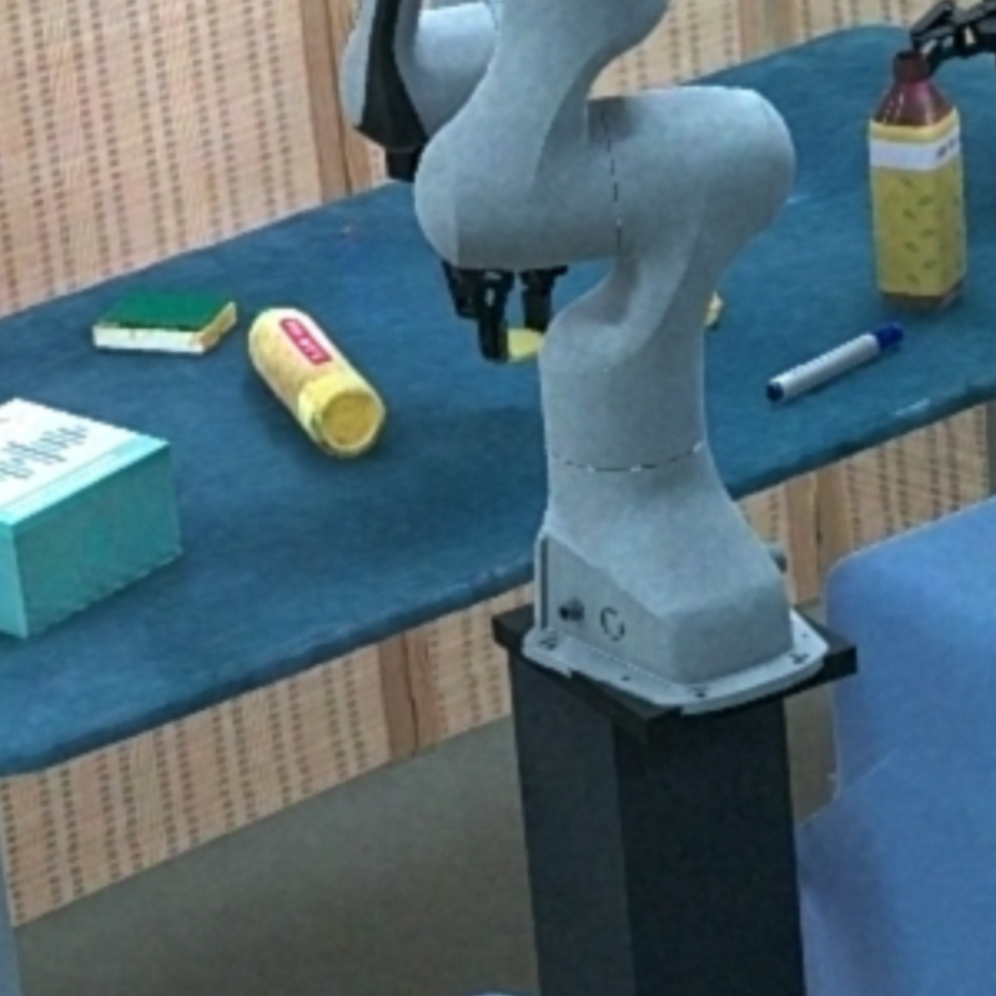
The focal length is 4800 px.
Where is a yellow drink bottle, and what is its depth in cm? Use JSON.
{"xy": [904, 227], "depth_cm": 383.6}
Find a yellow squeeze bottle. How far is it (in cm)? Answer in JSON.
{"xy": [317, 396], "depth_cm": 372.6}
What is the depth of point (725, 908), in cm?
340.6
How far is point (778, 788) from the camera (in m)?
3.395
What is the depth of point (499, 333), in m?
3.714
